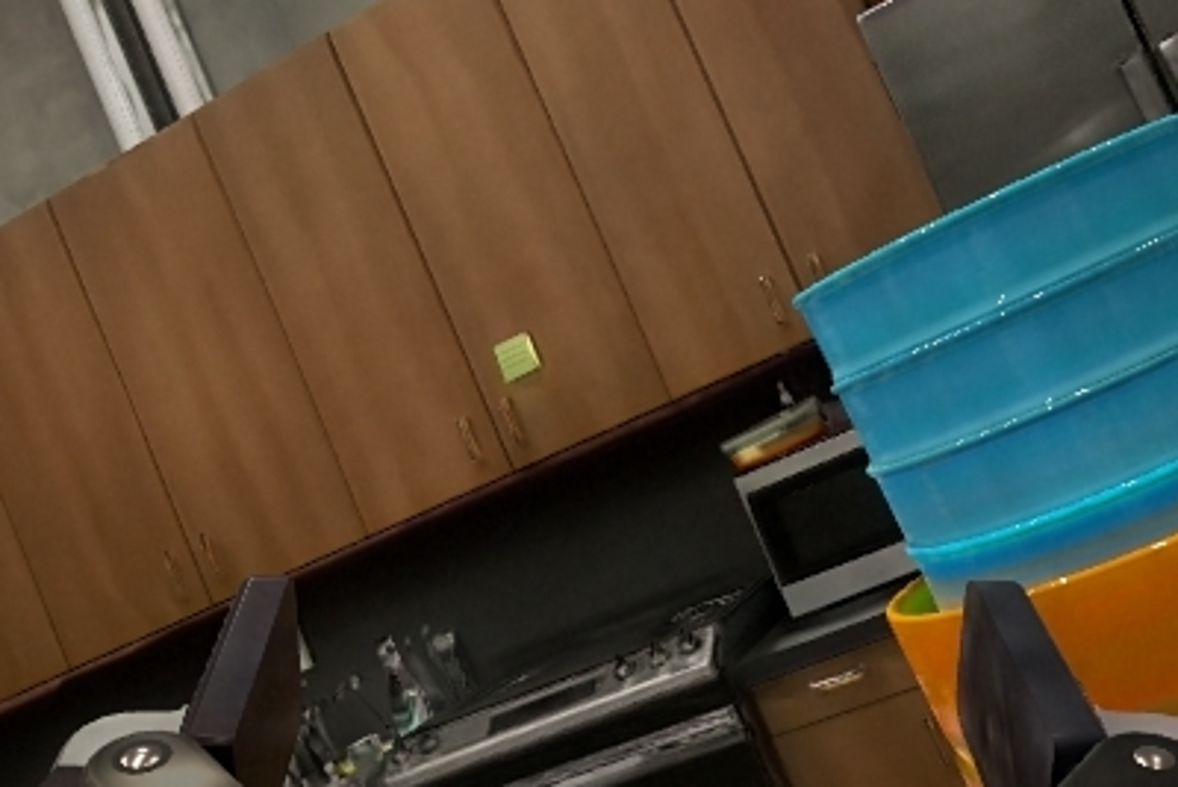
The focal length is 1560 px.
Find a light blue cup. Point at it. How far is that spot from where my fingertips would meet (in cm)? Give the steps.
Where the fingertips would meet: at (629, 596), depth ≈ 21.2 cm
Light blue cup: at (1041, 246), depth ≈ 23.5 cm
Ahead = object depth - fingertip depth = 23.5 - 21.2 = 2.3 cm
Right of the fingertips ≈ 6.3 cm
Down from the fingertips ≈ -5.0 cm
Straight-line distance = √(ahead² + right² + down²) = √(2.3² + 6.3² + (-5.0)²) = 8.4 cm
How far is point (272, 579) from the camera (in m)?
0.192
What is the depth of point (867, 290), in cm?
24.9
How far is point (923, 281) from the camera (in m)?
0.242
